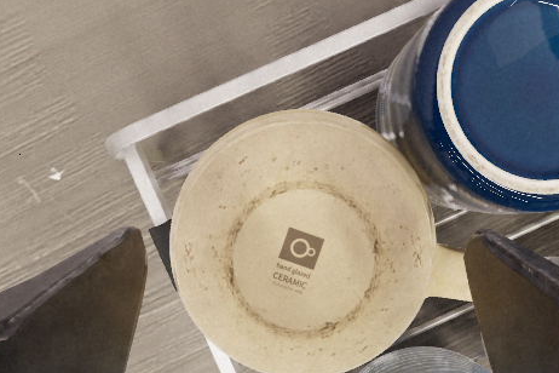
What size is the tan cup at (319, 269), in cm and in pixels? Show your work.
Actual size ≈ 9.3 cm
Endpoints: (236, 127), (372, 359)
Size in pixels = √((372 - 236)² + (359 - 127)²) = 269 px
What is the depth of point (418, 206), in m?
0.18
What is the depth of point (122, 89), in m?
0.30
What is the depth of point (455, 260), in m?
0.20
